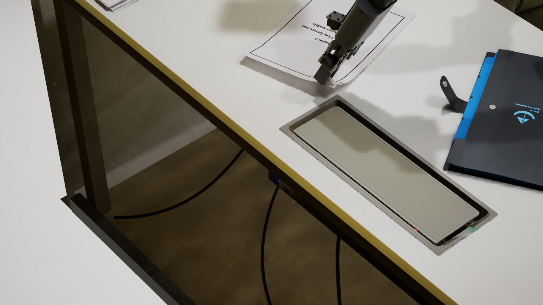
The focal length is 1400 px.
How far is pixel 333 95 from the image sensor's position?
99.90 inches

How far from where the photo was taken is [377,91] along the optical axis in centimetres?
254.3

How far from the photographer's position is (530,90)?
2511 mm

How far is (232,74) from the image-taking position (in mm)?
2590

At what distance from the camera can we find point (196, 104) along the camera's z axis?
8.541 feet

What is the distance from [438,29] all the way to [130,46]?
596 millimetres

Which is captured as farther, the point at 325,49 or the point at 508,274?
the point at 325,49

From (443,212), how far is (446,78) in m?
0.293

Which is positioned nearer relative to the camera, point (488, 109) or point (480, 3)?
point (488, 109)

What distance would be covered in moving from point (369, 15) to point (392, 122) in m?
0.235

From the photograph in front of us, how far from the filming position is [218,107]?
252.3 centimetres

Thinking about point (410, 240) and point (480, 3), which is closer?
point (410, 240)

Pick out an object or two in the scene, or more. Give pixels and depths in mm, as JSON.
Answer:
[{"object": "grey cable port lid", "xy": [379, 173], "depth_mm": 2387}]

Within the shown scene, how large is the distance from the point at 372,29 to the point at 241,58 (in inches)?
12.26

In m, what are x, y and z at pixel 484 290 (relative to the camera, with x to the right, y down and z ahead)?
(0.335, 0.217, 2.192)

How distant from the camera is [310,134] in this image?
246.2 centimetres

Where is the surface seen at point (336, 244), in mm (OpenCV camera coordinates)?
(120, 170, 2577)

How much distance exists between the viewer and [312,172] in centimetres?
239.5
